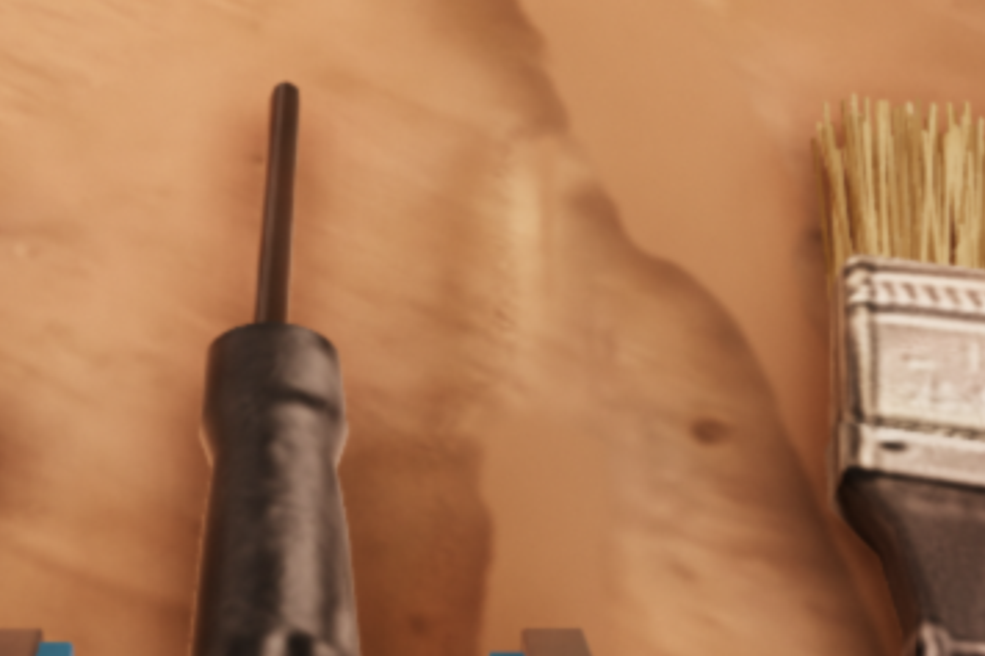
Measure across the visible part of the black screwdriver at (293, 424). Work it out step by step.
True size: about 1.8 cm
Opposite edges: (199, 424), (348, 424)
Size in pixels = 348 - 199 = 149 px
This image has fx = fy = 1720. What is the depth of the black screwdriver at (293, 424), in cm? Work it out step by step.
Depth = focal length * true size / size in pixels = 1720 * 1.8 / 149 = 20.8 cm
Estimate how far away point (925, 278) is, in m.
0.221
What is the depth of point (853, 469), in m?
0.206
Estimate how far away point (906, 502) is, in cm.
20.3
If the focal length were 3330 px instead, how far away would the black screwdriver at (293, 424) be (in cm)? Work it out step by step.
Depth = focal length * true size / size in pixels = 3330 * 1.8 / 149 = 40.2 cm
